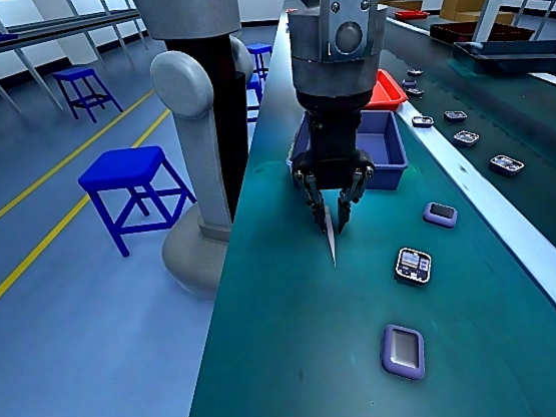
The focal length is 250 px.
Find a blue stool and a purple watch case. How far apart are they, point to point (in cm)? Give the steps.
Blue stool: pixel (107, 174), depth ≈ 104.4 cm
Purple watch case: pixel (447, 217), depth ≈ 35.6 cm
Gap in the image plane ≈ 107.1 cm
Depth gap = 104.4 - 35.6 = 68.8 cm
Total distance = √(gap in the image plane² + depth gap²) = √(107.1² + 68.8²) = 127.3 cm
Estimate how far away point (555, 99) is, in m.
0.684
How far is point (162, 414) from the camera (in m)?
0.810
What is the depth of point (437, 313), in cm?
27.1
